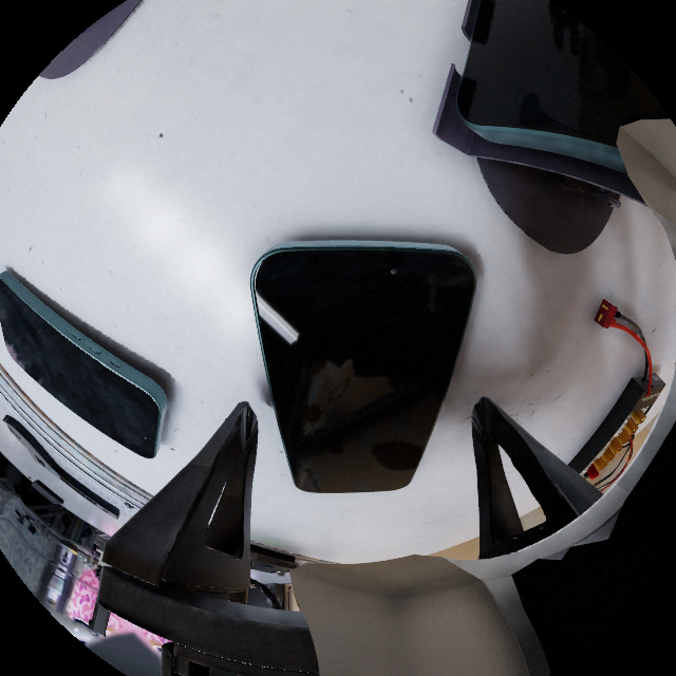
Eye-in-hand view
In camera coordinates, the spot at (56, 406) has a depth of 127 millimetres.
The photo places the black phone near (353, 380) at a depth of 99 millimetres.
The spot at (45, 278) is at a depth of 79 millimetres.
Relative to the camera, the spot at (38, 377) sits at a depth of 99 millimetres.
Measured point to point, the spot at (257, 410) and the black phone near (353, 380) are 53 millimetres apart.
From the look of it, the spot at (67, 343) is 86 millimetres from the camera.
